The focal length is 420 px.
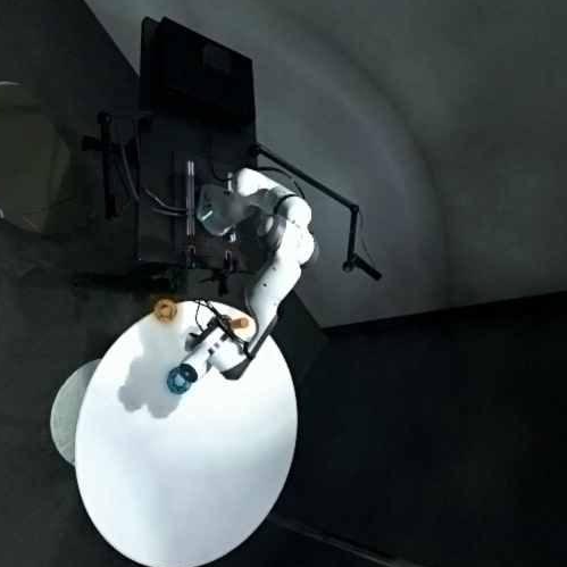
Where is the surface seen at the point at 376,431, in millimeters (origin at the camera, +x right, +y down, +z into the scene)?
(516, 806, 2399)

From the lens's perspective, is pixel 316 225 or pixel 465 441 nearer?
pixel 465 441

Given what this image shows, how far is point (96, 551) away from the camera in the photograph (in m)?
2.246

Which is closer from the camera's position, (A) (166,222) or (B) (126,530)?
(B) (126,530)

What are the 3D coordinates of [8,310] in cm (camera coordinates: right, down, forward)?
(-143.0, 13.1, 216.2)

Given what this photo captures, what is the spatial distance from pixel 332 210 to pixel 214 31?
131.0cm

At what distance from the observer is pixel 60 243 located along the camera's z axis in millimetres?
2378

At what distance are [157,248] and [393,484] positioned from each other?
5.056ft

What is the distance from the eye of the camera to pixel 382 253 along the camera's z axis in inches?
108.05

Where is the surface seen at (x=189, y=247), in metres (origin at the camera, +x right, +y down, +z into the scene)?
(-0.384, -0.156, 1.680)

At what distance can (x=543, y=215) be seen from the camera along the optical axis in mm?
2055

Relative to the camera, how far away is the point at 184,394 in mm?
1571

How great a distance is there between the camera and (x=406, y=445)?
2193 millimetres

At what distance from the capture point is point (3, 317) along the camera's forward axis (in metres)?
2.144

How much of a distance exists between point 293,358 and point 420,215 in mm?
1530

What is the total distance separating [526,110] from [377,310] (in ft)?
5.429

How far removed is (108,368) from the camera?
1.414 m

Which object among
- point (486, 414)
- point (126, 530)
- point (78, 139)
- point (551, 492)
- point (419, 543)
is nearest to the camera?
point (126, 530)

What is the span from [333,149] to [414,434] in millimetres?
1633

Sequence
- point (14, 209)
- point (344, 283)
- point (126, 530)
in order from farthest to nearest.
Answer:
point (344, 283)
point (14, 209)
point (126, 530)

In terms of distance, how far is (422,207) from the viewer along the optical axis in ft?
7.798

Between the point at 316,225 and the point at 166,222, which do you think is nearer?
the point at 166,222

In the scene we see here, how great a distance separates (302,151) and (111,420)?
6.126 ft
